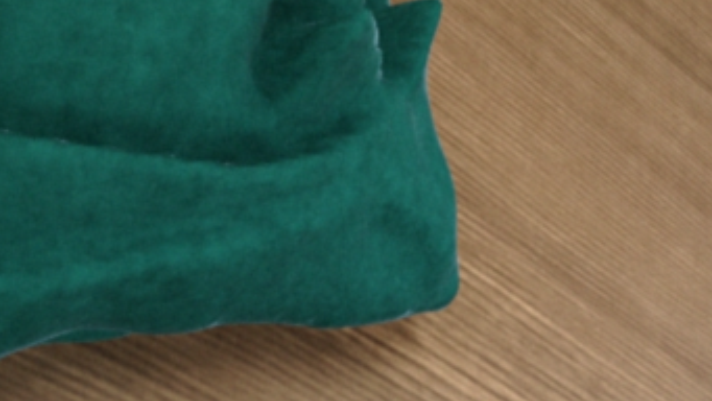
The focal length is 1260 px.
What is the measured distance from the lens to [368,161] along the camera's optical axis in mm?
218

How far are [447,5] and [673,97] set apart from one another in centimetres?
9.3

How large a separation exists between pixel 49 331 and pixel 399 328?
0.11 metres

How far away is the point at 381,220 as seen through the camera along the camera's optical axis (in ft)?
0.75

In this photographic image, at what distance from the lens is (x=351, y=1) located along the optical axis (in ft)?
0.74

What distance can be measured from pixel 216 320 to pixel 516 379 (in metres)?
0.11

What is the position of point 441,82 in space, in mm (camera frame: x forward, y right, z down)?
(309, 21, -29)

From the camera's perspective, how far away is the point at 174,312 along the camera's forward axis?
201 millimetres

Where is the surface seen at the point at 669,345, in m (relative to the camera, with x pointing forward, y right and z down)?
(0.339, 0.085, 0.039)

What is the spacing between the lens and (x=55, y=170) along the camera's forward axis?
172 millimetres

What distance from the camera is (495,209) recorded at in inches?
12.15

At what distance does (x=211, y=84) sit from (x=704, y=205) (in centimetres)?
21.4

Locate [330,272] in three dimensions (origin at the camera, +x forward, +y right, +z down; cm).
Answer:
(22.2, -0.4, 1.3)

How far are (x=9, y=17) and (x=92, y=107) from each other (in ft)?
0.06

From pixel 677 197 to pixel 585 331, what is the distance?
0.07 meters

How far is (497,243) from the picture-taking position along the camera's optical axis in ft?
1.00

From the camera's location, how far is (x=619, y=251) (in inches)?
13.25

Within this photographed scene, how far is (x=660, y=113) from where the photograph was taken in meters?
0.37
